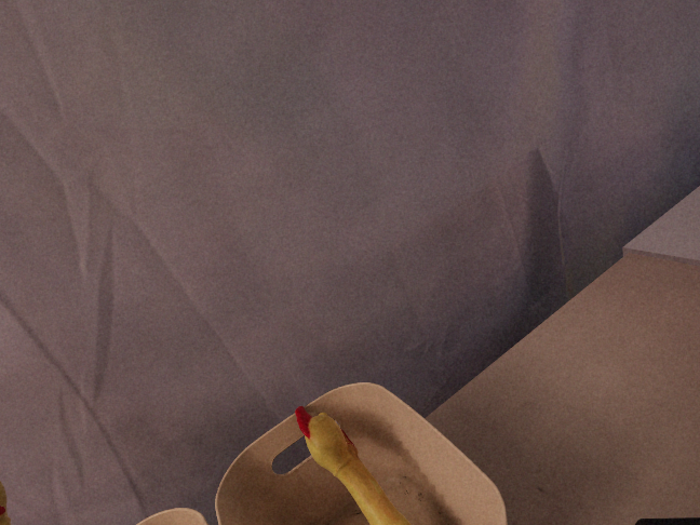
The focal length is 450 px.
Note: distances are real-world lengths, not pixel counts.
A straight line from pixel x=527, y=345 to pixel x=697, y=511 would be 11.7 in long.
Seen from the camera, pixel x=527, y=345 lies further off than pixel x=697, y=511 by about 10.9 in.
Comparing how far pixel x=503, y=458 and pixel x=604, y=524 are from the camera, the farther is pixel x=503, y=458.
